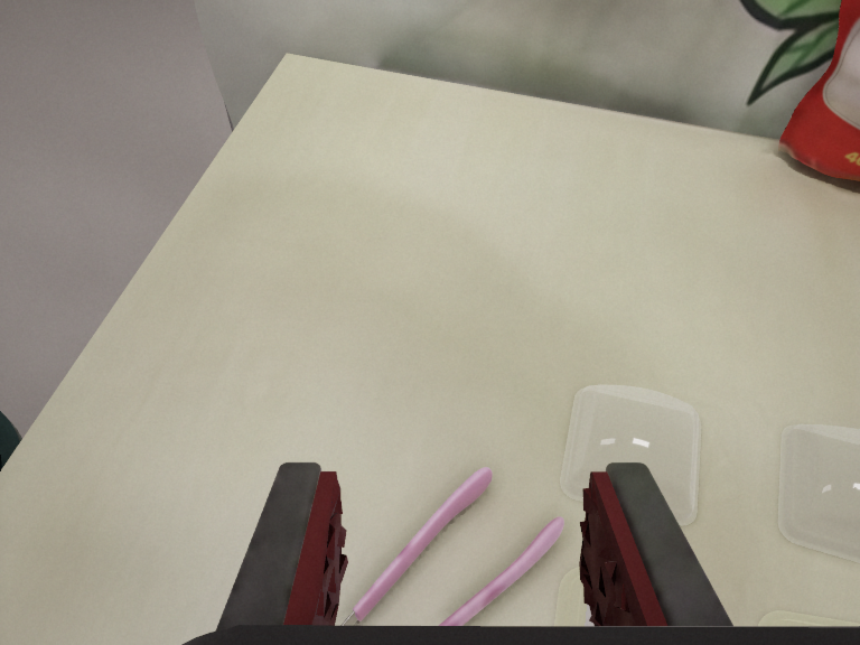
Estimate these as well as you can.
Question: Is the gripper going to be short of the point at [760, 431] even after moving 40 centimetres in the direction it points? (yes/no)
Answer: No.

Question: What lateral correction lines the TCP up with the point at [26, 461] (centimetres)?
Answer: Left: 22.5 centimetres.

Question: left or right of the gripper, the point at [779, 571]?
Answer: Right.

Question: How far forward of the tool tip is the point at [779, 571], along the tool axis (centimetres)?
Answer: 20.7 centimetres.

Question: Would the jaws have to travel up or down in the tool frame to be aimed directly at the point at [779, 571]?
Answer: Down.

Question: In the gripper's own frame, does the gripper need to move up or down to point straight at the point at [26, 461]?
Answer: Down.

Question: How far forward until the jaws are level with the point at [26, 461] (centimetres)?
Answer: 25.7 centimetres.

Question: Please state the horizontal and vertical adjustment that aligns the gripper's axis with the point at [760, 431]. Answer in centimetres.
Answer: Right: 18.2 centimetres, then down: 15.2 centimetres.

